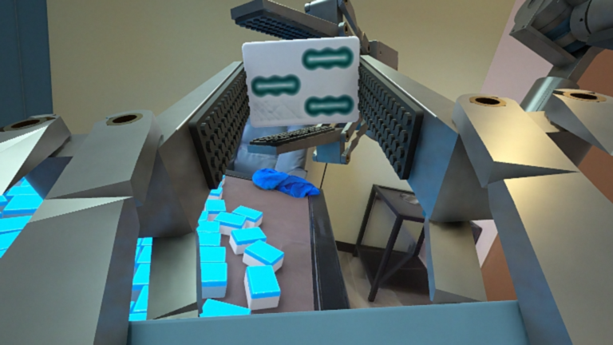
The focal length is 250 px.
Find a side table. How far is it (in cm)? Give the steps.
Pixel: (409, 271)
Edge pixels: (386, 186), (393, 296)
Apparent size = sqrt((393 - 386)^2 + (296 - 186)^2) = 110 px
Real size ≈ 67.0 cm
Distance = focal length * real size / apparent size = 250 * 67.0 / 110 = 152.3 cm
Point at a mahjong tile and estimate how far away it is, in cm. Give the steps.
Pixel: (260, 249)
Edge pixels: (244, 250), (283, 260)
Apparent size = sqrt((283 - 244)^2 + (260 - 250)^2) = 40 px
Real size ≈ 6.1 cm
Distance = focal length * real size / apparent size = 250 * 6.1 / 40 = 38.1 cm
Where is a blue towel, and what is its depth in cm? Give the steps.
Pixel: (296, 187)
Edge pixels: (253, 174), (319, 193)
Apparent size = sqrt((319 - 253)^2 + (193 - 174)^2) = 69 px
Real size ≈ 19.5 cm
Distance = focal length * real size / apparent size = 250 * 19.5 / 69 = 70.7 cm
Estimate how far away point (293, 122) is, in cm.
11.6
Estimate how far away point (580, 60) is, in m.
0.475
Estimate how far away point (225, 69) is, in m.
0.104
